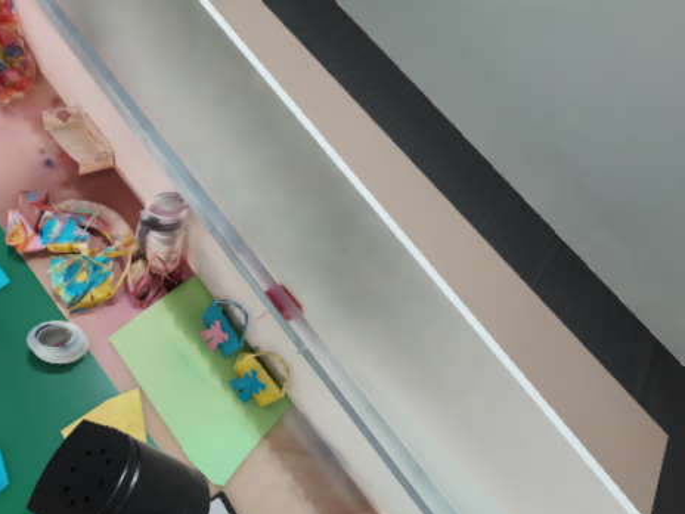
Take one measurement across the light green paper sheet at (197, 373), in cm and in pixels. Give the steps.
Actual size ≈ 37.4 cm
Edges: (147, 307), (253, 447)
Size in the image = √((253 − 147)² + (447 − 307)²) = 176 px
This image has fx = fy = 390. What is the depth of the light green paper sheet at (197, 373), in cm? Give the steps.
Distance = focal length × actual size / size in the image = 390 × 37.4 / 176 = 82.9 cm
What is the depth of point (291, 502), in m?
0.794
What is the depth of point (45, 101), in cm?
95.6
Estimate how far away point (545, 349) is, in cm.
124.6
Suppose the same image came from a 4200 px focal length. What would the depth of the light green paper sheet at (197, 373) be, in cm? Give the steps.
Distance = focal length × actual size / size in the image = 4200 × 37.4 / 176 = 892.5 cm
